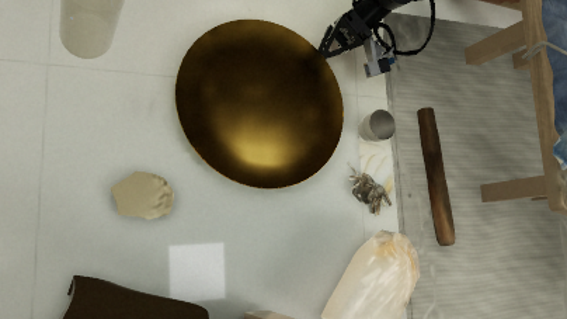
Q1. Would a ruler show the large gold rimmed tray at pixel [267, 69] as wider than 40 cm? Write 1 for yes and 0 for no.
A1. 0

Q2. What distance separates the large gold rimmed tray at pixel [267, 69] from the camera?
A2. Estimated at 102.2 cm.

